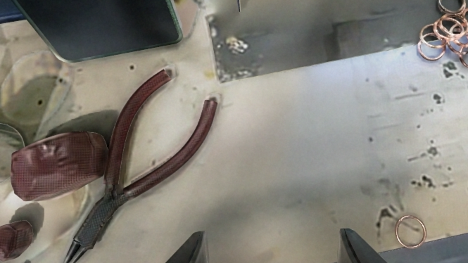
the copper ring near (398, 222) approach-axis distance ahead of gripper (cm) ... 10
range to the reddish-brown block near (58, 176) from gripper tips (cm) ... 16
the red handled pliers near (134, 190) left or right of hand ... left
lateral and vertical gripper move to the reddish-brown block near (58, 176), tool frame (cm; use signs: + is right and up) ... (-12, -4)
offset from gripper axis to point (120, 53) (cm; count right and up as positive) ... (-10, 2)
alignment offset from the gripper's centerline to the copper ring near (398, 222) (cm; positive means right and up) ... (8, -8)
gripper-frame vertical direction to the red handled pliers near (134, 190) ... down
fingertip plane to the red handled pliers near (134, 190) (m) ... 0.10
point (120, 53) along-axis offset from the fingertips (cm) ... 16
